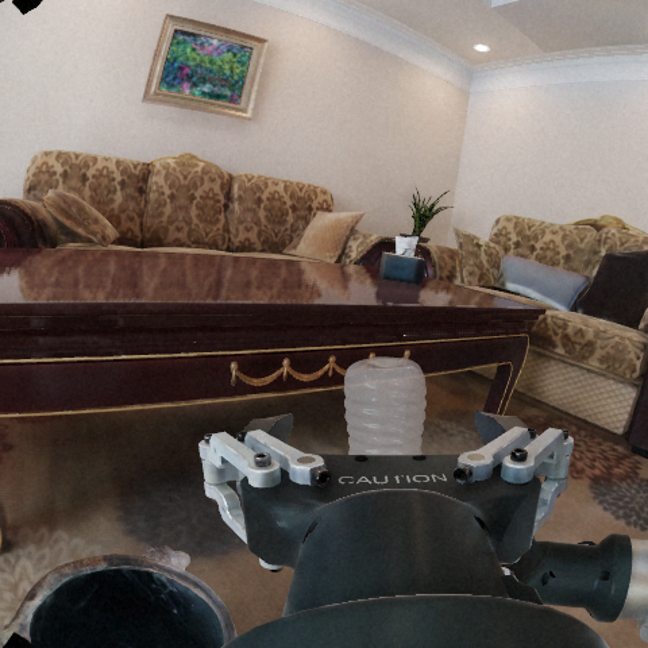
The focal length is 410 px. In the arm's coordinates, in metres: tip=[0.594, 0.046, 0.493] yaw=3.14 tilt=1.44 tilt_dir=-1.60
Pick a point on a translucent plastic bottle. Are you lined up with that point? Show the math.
Translucent plastic bottle: pixel (373, 419)
Spot straight below the gripper: below the image
Offset right in the image ≈ -0.004 m
Offset up in the image ≈ 0.021 m
Image right, in the arm's axes = (cos(yaw), sin(yaw)) = (cos(3.14), sin(3.14)) = (-1.000, 0.002)
Image up, in the arm's axes = (-sin(yaw), cos(yaw)) = (-0.002, -1.000)
Move = offset right * image right + offset up * image up = -0.004 * (-1.000, 0.002) + 0.021 * (-0.002, -1.000) = (0.004, -0.021) m
New position = tip + move = (0.594, 0.046) + (0.004, -0.021) = (0.598, 0.025) m
Length of the move = sqrt(0.004^2 + (-0.021)^2) = 0.021 m
Lined up (within 0.02 m)? 0.021 >= 0.02, so no
